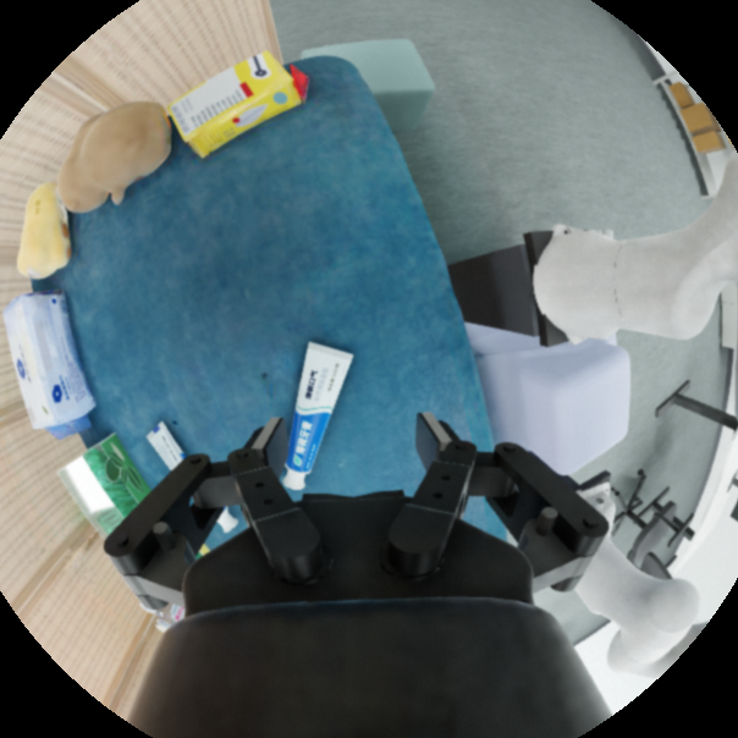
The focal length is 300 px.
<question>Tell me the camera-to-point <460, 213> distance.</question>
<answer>1051 mm.</answer>
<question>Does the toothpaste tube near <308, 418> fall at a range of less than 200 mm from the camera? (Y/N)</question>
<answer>N.</answer>
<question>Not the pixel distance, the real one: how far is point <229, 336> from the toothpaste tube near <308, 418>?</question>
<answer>151 mm.</answer>
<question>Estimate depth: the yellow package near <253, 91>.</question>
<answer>241 mm.</answer>
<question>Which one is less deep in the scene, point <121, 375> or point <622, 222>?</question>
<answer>Point <121, 375>.</answer>
